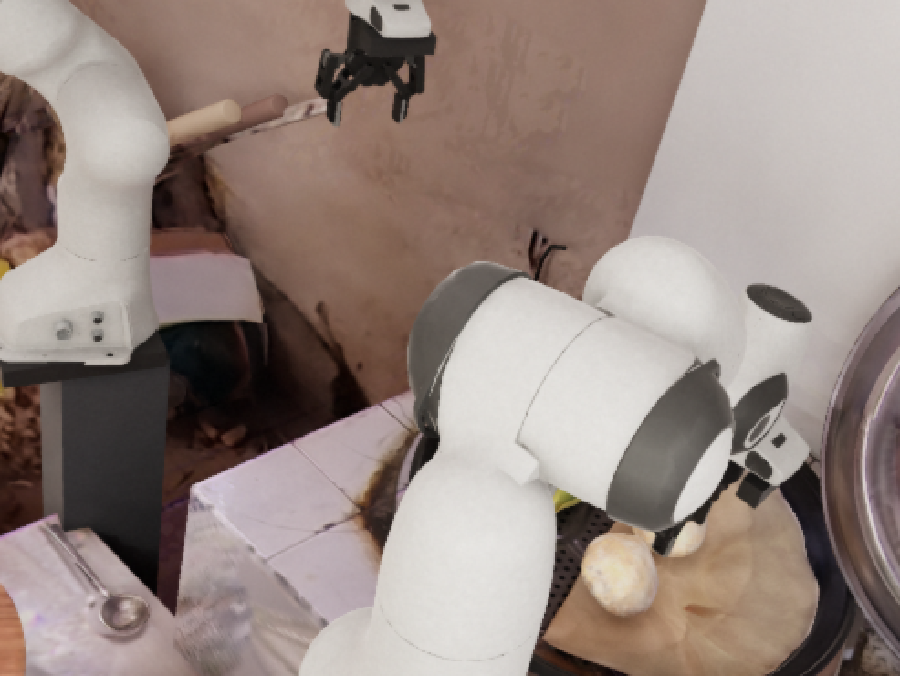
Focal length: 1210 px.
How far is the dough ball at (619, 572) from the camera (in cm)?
154.8
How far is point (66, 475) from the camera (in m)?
1.711
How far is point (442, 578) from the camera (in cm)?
70.5
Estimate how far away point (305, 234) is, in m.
2.625
